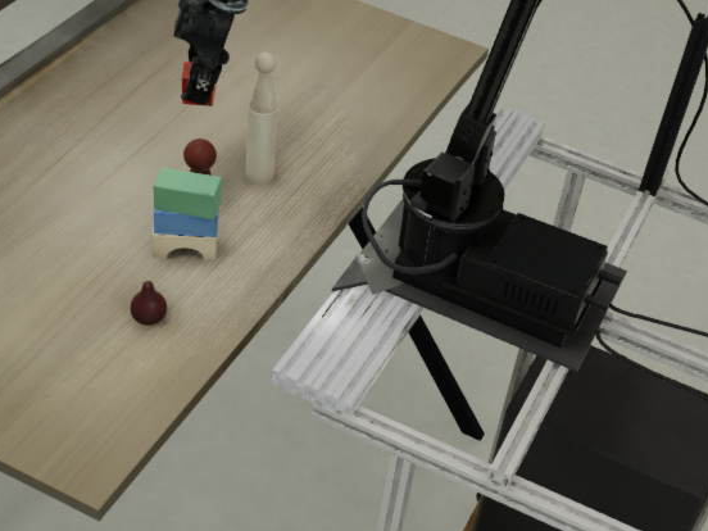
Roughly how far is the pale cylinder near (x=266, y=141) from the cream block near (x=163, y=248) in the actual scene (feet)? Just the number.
0.5
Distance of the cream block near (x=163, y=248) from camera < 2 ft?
no
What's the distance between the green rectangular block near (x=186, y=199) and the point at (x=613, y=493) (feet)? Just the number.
2.1
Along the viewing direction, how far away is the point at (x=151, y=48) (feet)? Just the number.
4.7
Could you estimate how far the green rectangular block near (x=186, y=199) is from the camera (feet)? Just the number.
3.7
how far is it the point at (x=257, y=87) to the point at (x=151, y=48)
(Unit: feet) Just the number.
0.9
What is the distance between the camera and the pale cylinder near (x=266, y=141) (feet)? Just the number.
4.0
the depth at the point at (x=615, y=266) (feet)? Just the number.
4.0
